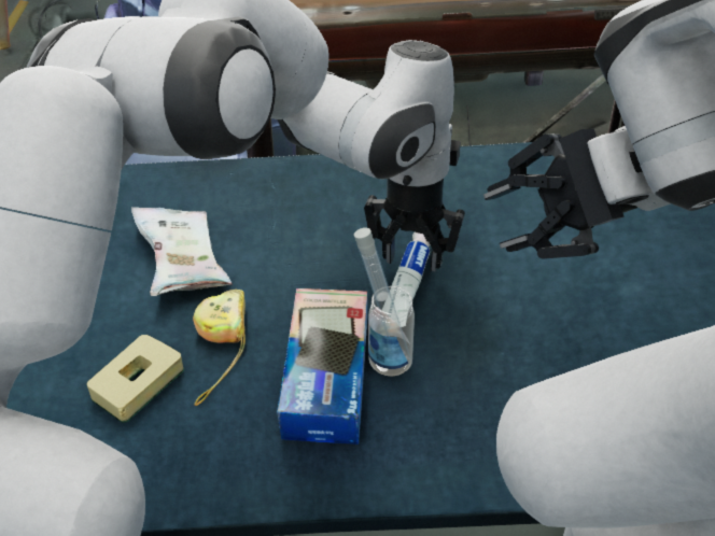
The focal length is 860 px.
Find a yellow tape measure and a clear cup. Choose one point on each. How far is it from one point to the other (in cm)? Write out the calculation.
Yellow tape measure: pixel (222, 311), depth: about 116.8 cm
Clear cup: pixel (393, 361), depth: about 108.7 cm
Offset in the image plane: about 23.1 cm
Depth offset = 116.8 - 108.7 = 8.1 cm
Distance = sqrt(offset in the image plane^2 + depth offset^2) = sqrt(23.1^2 + 8.1^2) = 24.5 cm
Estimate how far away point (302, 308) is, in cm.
114.7
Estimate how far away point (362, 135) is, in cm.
98.2
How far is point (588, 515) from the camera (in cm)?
56.2
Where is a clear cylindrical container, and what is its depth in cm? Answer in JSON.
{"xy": [377, 277], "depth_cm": 103.6}
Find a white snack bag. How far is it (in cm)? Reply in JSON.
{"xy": [165, 233], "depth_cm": 129.6}
